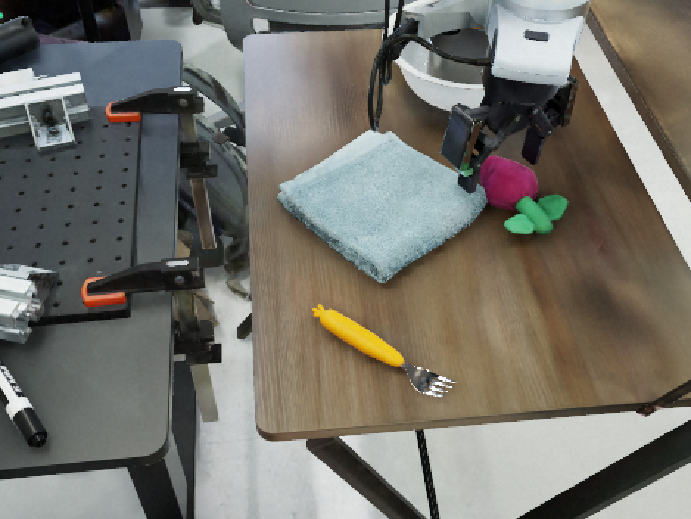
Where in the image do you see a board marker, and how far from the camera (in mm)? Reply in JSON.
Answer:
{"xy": [25, 425], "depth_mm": 604}

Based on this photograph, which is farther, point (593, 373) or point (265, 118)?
point (265, 118)

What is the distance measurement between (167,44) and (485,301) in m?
0.540

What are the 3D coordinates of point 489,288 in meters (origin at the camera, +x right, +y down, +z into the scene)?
(0.143, 0.029, 0.772)

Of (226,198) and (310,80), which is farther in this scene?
(226,198)

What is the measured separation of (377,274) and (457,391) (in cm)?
14.5

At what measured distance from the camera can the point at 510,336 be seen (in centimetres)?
73.1

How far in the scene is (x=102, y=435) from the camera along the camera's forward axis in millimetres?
618

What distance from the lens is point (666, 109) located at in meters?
0.764

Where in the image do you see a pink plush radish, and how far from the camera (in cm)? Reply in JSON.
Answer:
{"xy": [498, 183], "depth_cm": 82.7}

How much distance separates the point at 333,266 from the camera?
2.586 ft

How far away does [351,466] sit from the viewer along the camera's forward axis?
71.2cm

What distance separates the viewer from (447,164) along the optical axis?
0.900 m

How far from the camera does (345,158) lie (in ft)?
2.852

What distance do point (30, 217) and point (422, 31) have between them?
41.9 cm

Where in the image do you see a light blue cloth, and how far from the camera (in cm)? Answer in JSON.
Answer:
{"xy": [400, 213], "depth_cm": 80.8}

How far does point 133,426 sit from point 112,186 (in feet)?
0.922

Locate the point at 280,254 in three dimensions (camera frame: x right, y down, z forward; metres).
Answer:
(-0.067, -0.005, 0.798)

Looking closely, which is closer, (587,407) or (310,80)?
(587,407)

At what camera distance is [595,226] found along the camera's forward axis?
2.738 feet

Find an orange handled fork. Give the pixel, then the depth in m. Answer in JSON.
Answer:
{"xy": [370, 347], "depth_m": 0.702}
